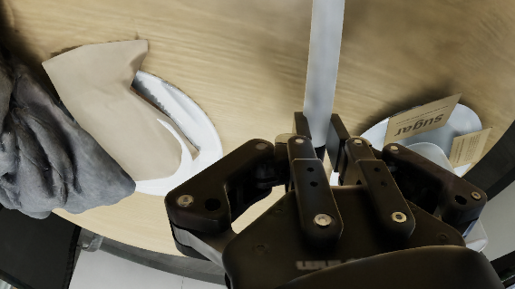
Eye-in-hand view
How far should the fingers shift up or down, in the wrist frame, to be in line with the small brown packet near (459,154)?
Answer:
64 mm down.
The distance from the gripper fingertips to the brown sugar packet near (402,121) is what?
Answer:
About 98 mm.
how far is the small brown packet near (459,154) in front of gripper along the direction its pointing
Answer:
About 60 mm.
the brown paper napkin near (138,144) less than 70 mm from the end effector fingertips
Write 1 for yes and 0 for no.
Answer:
0
The small brown packet near (459,154), left or right of the fingertips, and how much?
Answer:
189 mm to the right.
